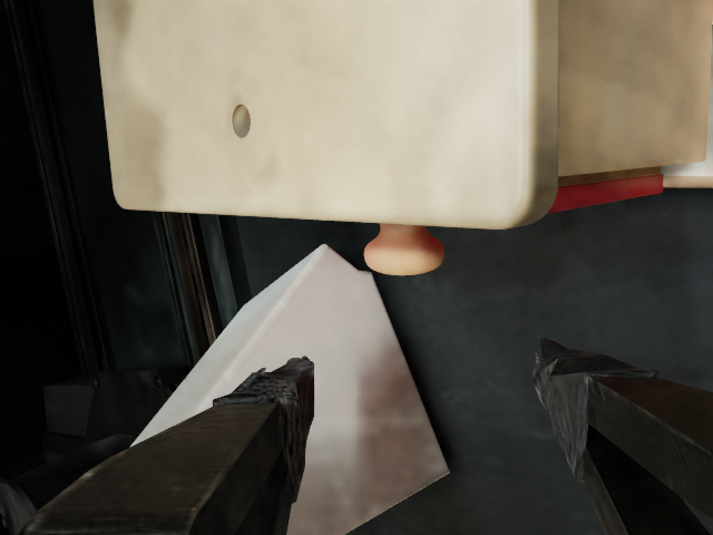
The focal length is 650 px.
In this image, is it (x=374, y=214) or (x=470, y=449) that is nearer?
(x=374, y=214)

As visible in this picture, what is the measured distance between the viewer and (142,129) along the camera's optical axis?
188 mm

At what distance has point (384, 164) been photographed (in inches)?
4.81

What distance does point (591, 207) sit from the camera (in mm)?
211

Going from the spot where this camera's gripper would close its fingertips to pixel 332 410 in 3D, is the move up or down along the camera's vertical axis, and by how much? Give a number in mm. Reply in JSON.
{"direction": "down", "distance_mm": 31}

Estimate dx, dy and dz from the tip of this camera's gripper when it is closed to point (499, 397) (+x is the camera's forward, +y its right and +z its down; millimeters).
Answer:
(99, 40, 28)

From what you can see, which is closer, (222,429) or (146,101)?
(222,429)

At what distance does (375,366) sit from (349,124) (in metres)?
0.15

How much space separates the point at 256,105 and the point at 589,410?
95 mm

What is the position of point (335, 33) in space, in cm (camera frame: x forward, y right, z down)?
(12.6, -0.4, -4.5)

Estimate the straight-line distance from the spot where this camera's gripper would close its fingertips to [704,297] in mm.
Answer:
97

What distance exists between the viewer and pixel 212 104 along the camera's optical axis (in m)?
0.16

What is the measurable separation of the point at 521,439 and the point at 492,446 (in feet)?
0.05

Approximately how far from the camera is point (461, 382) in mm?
261

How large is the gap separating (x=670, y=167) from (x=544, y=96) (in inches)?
3.91

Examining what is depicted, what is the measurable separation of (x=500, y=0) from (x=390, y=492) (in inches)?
7.44

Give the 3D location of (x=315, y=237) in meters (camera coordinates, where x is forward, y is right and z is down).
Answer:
(0.312, -0.019, -0.014)

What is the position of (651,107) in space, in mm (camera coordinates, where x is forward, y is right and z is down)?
(146, 66, -36)

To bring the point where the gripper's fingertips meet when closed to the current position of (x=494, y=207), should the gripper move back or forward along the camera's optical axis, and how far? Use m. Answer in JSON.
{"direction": "back", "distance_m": 0.043}

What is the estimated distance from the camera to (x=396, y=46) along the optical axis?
11.6 centimetres

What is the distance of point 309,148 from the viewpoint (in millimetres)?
137

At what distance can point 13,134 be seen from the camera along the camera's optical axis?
50.3 cm

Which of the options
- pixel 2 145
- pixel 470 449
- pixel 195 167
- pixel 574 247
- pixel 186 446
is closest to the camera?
pixel 186 446

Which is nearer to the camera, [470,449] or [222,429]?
[222,429]

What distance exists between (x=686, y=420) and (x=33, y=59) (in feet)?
1.75

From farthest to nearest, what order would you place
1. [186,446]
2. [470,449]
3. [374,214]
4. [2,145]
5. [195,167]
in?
[2,145], [470,449], [195,167], [374,214], [186,446]

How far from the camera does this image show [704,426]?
0.09m
